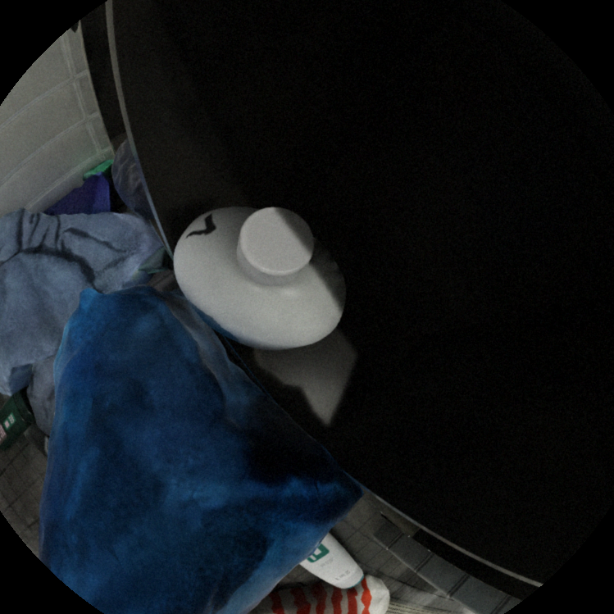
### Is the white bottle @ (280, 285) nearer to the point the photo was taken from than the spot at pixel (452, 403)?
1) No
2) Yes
2)

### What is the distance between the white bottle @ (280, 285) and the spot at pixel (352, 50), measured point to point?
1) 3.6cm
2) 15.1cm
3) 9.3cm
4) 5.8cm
2)

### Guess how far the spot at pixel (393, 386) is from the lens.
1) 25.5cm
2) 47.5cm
1)

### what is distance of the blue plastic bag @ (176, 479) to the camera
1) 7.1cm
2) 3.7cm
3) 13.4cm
1)

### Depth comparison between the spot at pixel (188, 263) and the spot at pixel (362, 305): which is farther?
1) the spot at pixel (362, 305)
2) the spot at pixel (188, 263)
1)

